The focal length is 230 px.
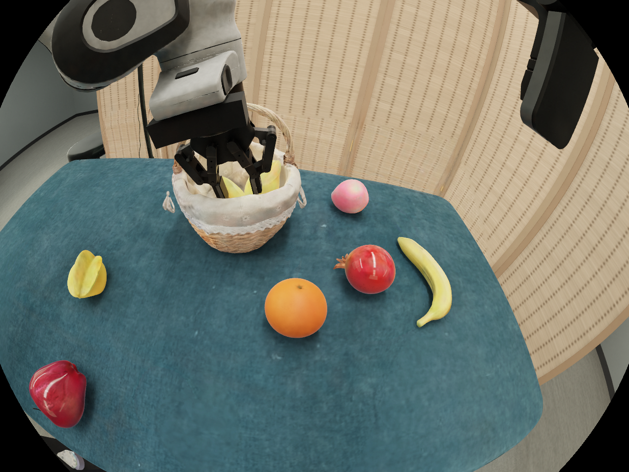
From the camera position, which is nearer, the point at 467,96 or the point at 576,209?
the point at 576,209

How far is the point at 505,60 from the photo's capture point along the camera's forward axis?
0.531 metres

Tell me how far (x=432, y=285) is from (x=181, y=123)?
1.410ft

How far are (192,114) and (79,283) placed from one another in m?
0.293

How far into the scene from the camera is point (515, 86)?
1.756 feet

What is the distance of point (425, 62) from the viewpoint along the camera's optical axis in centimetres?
71.2

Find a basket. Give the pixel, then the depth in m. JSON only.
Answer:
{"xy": [235, 231], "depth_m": 0.300}

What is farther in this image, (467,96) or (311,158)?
(311,158)

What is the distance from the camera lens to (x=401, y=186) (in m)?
1.124

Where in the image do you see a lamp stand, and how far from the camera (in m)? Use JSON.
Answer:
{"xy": [142, 93], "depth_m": 0.589}

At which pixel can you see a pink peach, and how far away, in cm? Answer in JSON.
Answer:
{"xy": [351, 195], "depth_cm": 46.5}

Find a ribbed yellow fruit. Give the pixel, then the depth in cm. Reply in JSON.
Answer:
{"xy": [79, 282], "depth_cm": 20.7}

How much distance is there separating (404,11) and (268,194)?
3.282 ft

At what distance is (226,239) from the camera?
0.319 meters

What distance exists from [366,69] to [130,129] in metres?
1.264

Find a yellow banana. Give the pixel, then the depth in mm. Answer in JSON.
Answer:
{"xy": [439, 284], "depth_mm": 365}

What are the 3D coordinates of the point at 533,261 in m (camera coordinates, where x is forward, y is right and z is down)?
(0.549, 0.754, 0.087)

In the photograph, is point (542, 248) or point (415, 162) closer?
point (542, 248)

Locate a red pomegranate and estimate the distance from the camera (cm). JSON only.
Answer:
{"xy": [374, 275], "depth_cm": 31.5}

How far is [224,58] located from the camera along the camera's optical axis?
5.87 inches

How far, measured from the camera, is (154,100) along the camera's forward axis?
0.132 m

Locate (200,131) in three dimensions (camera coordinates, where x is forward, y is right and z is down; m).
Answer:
(0.171, -0.098, -0.090)

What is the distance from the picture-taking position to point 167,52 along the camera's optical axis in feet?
0.428
